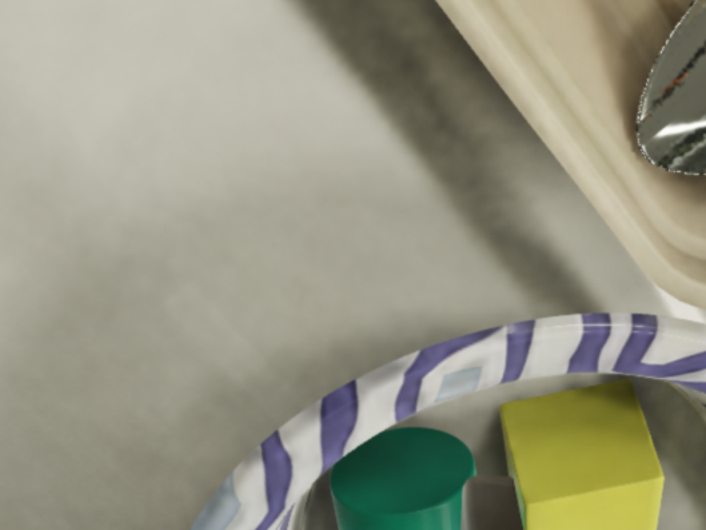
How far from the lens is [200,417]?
266 mm

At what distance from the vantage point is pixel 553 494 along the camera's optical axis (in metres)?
0.25

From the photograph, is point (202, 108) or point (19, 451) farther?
point (19, 451)

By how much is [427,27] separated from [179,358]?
3.33 inches

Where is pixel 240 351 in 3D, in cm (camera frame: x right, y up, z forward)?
(-2.3, -1.8, 25.9)

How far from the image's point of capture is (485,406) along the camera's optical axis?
0.27m

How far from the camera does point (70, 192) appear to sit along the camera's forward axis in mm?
241

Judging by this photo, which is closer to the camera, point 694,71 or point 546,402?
point 694,71

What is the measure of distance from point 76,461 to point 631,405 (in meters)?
0.12

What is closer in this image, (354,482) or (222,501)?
(222,501)

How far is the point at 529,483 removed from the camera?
0.25m

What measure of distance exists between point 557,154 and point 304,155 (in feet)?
0.18

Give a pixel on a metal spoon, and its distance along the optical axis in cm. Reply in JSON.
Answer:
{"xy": [702, 103], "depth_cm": 22.4}

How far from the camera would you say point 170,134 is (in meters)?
0.24

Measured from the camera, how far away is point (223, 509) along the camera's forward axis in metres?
0.22

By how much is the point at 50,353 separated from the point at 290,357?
48 mm

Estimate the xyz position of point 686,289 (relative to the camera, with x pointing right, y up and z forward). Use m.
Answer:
(0.060, -0.004, 0.219)

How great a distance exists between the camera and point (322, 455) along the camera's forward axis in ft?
0.73
